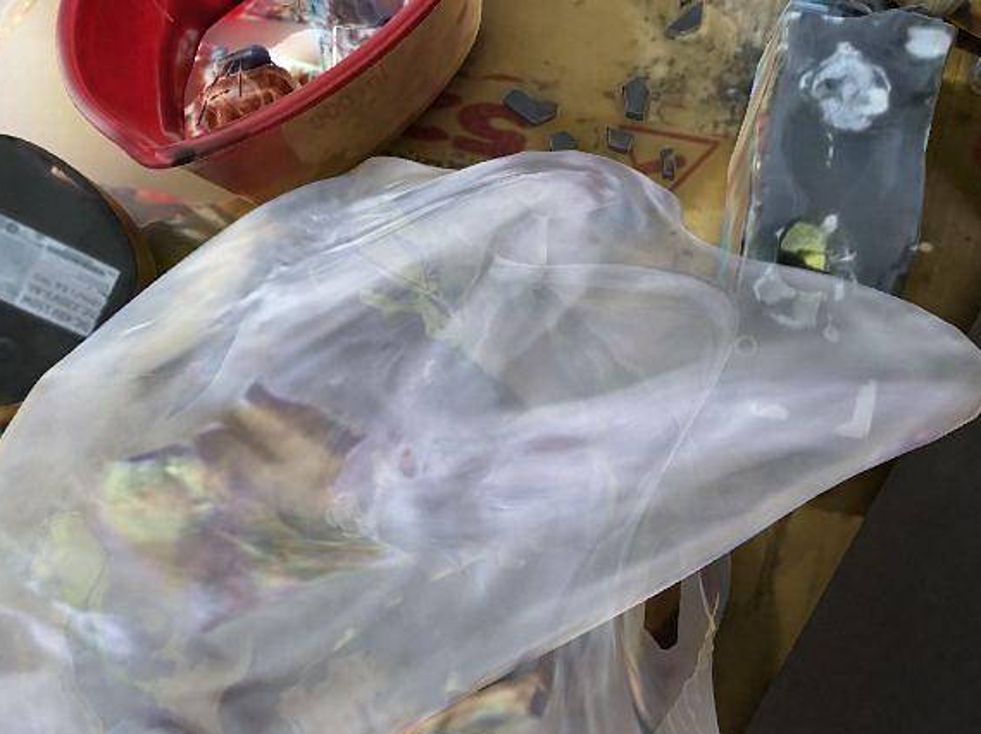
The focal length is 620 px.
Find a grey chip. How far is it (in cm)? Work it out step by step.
Location: (637, 100)
Endpoints: (629, 118), (639, 75)
Apparent span = sqrt((639 - 629)^2 + (118 - 75)^2) = 44 px
Real span ≈ 2.1 cm
Depth = focal length * real span / apparent span = 620 * 2.1 / 44 = 29.6 cm
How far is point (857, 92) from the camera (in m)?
0.26
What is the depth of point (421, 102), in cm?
31.3
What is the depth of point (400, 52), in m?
0.26
